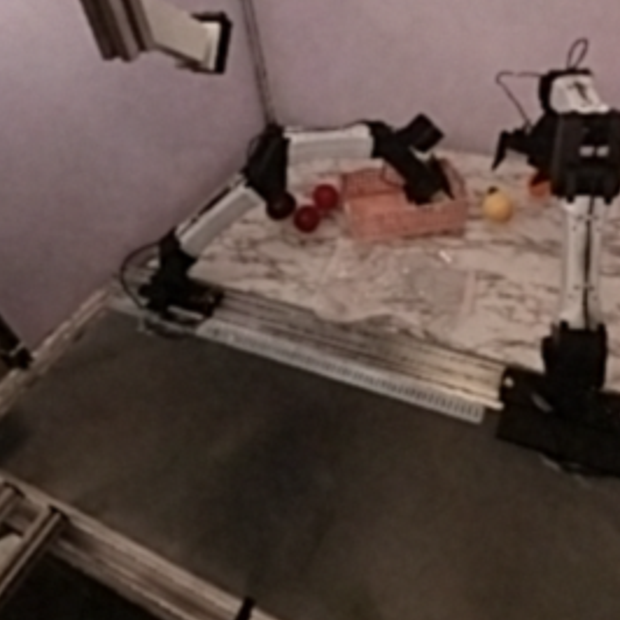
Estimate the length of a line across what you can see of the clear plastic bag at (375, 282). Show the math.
Real size ≈ 32.4 cm
Edges: (323, 275), (472, 295)
Size in pixels = √((472 - 323)² + (295 - 275)²) = 150 px
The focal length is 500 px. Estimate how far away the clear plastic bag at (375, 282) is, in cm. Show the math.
Depth = focal length × real size / size in pixels = 500 × 32.4 / 150 = 108.0 cm
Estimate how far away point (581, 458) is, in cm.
74.9
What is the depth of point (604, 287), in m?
1.009
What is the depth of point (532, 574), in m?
0.651
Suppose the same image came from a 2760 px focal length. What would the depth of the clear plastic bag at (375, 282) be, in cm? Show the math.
Depth = focal length × real size / size in pixels = 2760 × 32.4 / 150 = 596.2 cm
